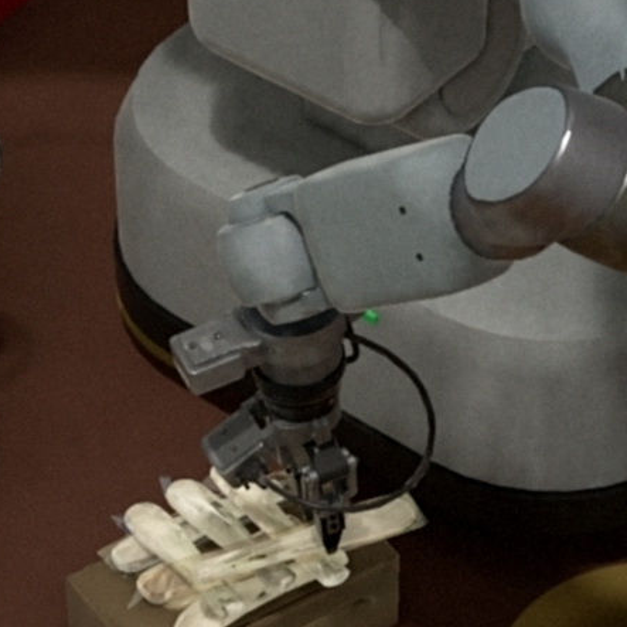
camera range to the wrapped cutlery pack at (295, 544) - 2.44 meters.
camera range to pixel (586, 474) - 2.57 meters.
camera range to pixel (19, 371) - 2.84 meters.
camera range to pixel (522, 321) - 2.50 meters.
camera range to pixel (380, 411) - 2.62 meters.
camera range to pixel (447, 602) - 2.62 meters.
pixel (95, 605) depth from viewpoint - 2.52 meters.
